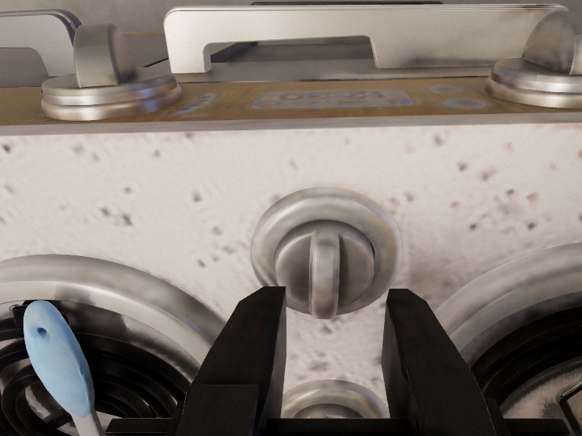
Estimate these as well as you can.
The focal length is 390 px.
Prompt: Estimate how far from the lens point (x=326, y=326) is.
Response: around 16.1 centimetres

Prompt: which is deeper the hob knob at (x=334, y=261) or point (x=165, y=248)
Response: point (x=165, y=248)

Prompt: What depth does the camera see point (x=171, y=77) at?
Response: around 17.3 centimetres

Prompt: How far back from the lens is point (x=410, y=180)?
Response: around 12.6 centimetres

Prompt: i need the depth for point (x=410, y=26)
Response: around 21.9 centimetres

